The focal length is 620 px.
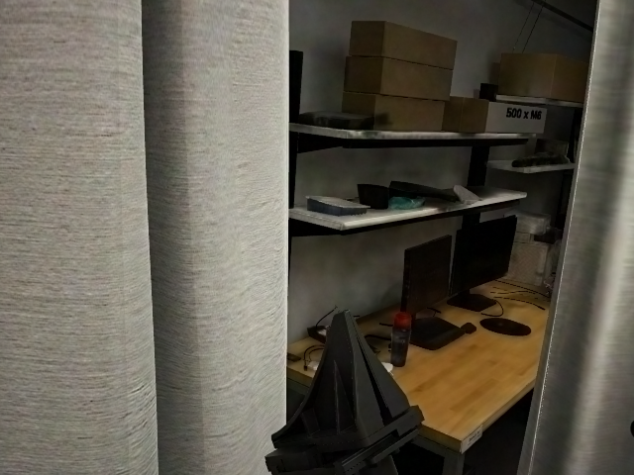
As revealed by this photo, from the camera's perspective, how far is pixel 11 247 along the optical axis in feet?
1.65

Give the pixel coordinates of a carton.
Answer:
(378, 103)

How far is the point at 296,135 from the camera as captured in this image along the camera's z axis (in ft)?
7.75

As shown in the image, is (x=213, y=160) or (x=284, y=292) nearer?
(x=213, y=160)

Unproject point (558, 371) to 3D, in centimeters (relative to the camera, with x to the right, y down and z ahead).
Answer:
(68.7, 38.2, 174.4)

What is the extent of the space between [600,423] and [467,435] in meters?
0.50

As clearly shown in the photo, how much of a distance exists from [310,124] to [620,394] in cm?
135.1

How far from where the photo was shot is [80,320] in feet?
1.65

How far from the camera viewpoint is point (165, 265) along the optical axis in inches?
25.33

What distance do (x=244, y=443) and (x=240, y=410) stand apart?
4.4 centimetres

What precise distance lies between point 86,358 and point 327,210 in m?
1.86

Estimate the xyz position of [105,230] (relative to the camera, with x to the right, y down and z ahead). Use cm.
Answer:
(-16.6, -0.6, 49.5)

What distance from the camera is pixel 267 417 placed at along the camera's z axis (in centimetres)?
75.4

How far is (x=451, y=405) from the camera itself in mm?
2248

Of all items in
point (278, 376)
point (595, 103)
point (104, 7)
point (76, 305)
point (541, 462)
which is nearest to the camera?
point (104, 7)

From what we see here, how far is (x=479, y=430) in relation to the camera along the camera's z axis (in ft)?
6.94

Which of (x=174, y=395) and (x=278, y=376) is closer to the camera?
(x=174, y=395)

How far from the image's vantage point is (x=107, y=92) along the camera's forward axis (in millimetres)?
479
